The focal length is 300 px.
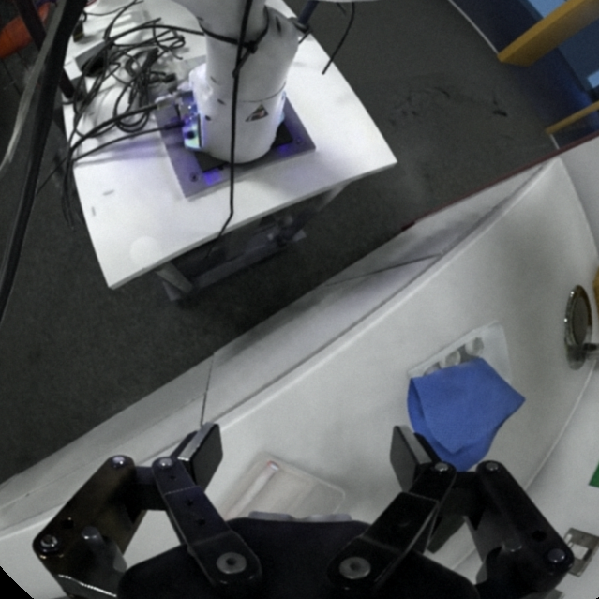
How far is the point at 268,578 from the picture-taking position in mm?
47

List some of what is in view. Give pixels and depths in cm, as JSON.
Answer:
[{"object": "blue cloth", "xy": [466, 418], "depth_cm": 28.4}]

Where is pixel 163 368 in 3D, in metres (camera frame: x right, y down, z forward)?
(-0.551, 0.287, 1.093)

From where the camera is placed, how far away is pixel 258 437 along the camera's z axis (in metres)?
0.30

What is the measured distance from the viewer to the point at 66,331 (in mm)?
981

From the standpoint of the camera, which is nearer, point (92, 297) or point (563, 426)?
point (563, 426)

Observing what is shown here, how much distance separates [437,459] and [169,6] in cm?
93.6

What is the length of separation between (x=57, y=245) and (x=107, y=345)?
1.645 ft

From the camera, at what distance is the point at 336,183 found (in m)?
0.51

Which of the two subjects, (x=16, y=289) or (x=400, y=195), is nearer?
(x=16, y=289)

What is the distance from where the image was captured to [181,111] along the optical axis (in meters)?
0.41

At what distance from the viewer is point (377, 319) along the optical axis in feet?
1.16

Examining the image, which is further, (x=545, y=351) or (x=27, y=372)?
(x=27, y=372)

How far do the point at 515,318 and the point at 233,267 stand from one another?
94.8 centimetres

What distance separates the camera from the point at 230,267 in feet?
3.63

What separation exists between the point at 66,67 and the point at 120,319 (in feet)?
3.06

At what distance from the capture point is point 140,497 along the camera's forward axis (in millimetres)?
81

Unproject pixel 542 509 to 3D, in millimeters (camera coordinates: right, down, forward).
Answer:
(494, 460, 355)
